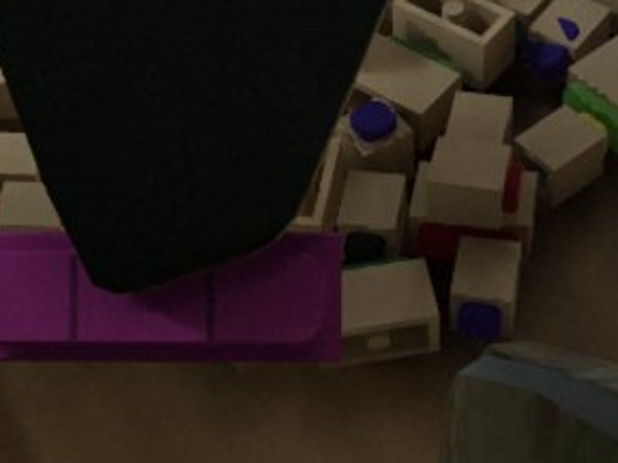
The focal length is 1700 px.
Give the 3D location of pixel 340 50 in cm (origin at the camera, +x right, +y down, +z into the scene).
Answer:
(0.2, -1.0, 9.6)

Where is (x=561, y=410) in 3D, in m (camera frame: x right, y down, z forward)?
(0.010, 0.007, 0.070)

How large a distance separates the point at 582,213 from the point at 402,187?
26 millimetres

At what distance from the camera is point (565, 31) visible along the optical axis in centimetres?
24.7

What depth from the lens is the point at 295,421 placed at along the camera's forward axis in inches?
8.61

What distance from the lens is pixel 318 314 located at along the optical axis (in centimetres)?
10.0

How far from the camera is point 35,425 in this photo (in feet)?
0.724

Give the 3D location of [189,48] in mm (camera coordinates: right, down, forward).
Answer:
(-7, -10, 94)

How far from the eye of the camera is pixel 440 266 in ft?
0.765

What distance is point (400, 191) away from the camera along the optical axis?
0.755ft

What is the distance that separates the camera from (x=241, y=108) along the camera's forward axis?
9.5 cm

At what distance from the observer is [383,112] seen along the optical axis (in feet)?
0.770

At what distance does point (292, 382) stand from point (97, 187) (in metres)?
0.130

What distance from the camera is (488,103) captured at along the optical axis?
9.42 inches
